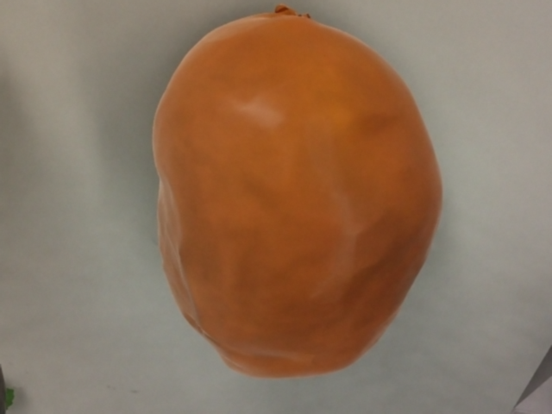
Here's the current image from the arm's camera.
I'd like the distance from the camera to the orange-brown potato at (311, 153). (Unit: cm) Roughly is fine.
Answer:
10 cm.
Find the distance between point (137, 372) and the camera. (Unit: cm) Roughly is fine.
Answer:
Maybe 24 cm.
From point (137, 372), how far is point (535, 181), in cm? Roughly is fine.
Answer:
Just about 16 cm.
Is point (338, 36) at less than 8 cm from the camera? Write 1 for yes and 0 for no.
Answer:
0
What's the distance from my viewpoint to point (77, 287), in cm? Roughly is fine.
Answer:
Roughly 20 cm from the viewpoint.
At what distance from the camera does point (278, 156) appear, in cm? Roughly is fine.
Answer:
Around 10 cm.
